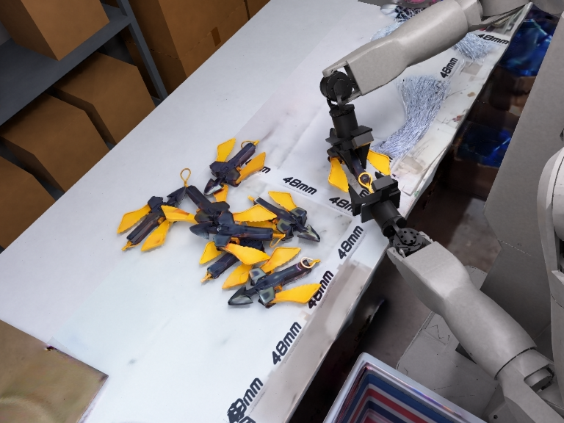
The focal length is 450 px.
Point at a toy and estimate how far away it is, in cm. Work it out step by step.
Pixel: (250, 257)
Edge pixels: (224, 251), (254, 204)
Span in the image = √((254 - 224)² + (251 - 204)²) = 56 px
Actual span ≈ 14.6 cm
Depth = focal length × actual span / span in the image = 450 × 14.6 / 56 = 117.3 cm
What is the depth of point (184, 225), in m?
1.25
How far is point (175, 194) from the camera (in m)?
1.28
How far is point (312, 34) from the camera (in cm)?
168.0
